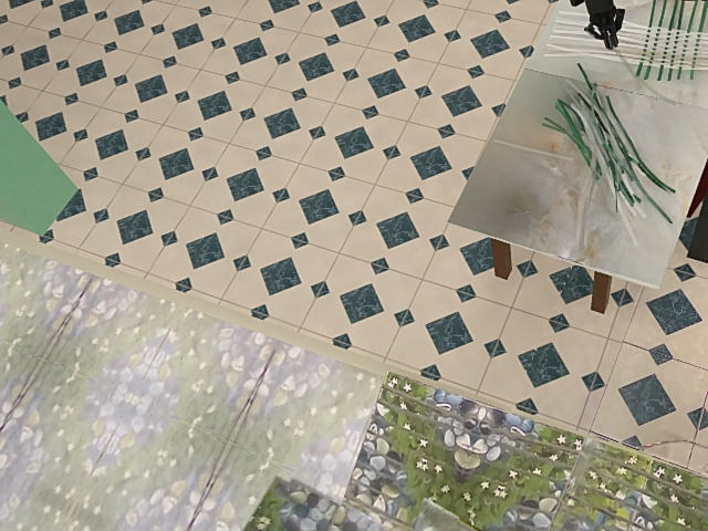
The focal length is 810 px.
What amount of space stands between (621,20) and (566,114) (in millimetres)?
304

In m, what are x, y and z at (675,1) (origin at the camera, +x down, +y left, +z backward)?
(-0.824, -1.003, -2.536)

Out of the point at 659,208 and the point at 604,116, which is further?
the point at 604,116

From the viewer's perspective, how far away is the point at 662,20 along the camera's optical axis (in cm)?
250.7

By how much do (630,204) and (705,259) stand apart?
0.591 metres

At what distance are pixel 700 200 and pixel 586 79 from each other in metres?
0.588

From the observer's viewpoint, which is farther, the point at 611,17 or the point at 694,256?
the point at 694,256

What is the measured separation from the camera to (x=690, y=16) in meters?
2.494

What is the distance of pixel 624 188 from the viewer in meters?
2.249

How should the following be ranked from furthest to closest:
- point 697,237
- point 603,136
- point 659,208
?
point 697,237, point 603,136, point 659,208

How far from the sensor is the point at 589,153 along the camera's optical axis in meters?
2.334

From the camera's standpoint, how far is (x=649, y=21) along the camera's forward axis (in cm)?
250.7

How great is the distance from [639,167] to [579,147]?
0.182 meters

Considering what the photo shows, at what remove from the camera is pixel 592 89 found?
2.443m

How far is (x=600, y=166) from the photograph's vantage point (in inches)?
90.90

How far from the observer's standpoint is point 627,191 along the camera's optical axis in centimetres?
224.2

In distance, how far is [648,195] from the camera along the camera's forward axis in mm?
2234

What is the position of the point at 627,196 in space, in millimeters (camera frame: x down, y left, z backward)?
(-190, -753, -2235)

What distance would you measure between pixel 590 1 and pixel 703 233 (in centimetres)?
80.5

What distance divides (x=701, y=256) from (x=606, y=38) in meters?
0.791

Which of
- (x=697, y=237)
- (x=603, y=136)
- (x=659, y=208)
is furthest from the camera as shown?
(x=697, y=237)

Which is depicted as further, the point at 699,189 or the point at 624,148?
the point at 699,189

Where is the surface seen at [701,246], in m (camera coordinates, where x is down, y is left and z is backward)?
(-0.062, -1.109, -2.591)
